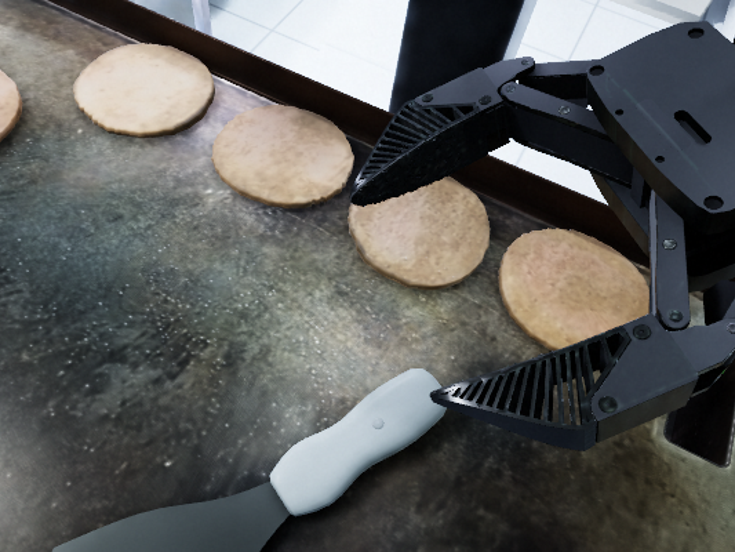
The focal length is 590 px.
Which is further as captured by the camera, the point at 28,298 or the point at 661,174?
the point at 28,298

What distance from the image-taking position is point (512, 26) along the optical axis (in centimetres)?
76.9

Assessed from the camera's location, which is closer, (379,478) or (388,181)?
(388,181)

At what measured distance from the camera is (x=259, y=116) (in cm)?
52.3

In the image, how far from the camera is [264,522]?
352 millimetres

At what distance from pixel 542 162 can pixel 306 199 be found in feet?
5.667

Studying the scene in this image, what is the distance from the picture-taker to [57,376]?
391 millimetres

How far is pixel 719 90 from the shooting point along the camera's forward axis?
20.2 cm

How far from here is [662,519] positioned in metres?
0.389

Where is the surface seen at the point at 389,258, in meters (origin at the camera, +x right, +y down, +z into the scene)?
(0.017, -0.013, 0.460)

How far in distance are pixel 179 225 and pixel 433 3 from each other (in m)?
0.512

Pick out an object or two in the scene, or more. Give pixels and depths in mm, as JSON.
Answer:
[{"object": "scraper", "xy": [250, 520], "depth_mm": 352}]

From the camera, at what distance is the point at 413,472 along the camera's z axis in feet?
1.263

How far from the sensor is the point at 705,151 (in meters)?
0.193

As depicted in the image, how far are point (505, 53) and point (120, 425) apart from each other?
0.681 metres

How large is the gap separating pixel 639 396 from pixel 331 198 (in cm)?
35.0

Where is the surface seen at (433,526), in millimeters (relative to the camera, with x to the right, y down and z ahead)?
(41, 156, 370)

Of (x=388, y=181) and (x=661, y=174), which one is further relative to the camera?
(x=388, y=181)
